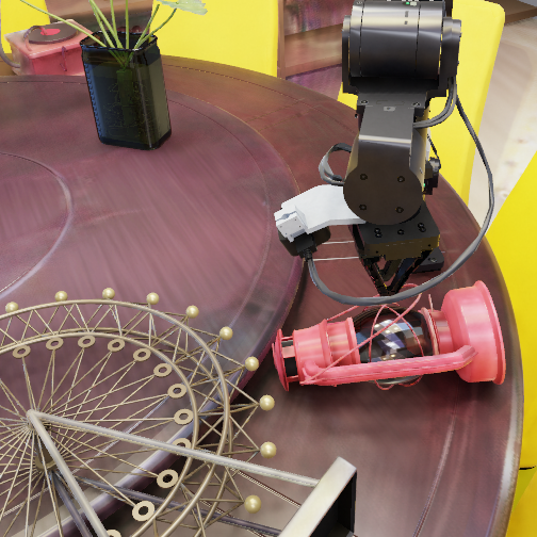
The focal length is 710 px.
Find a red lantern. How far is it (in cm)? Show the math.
Position in the image: (471, 323)
Edges: (272, 343), (500, 332)
Apparent size = sqrt((500 - 272)**2 + (343 - 332)**2) = 228 px
Actual size ~ 23.7 cm
Depth = focal length * actual size / apparent size = 710 * 23.7 / 228 = 73.8 cm
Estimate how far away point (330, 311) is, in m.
0.896
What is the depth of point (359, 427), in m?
0.743
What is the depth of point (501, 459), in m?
0.705
